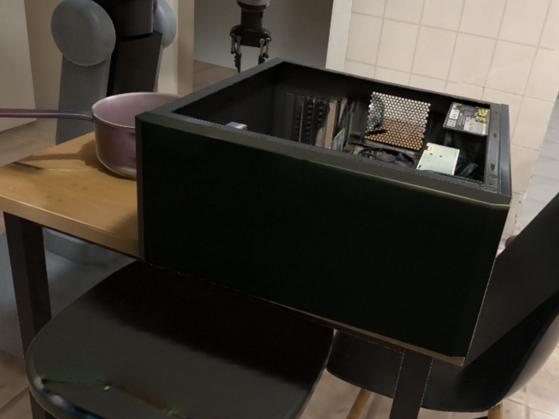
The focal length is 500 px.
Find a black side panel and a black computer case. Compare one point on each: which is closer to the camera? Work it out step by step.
Black side panel: pixel (513, 289), depth ≈ 94.3 cm
Black computer case: pixel (256, 218), depth ≈ 55.1 cm
Comparison: 55.1 < 94.3
Closer to the camera: black computer case
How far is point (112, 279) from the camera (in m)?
0.755
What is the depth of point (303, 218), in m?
0.535
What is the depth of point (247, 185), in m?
0.540
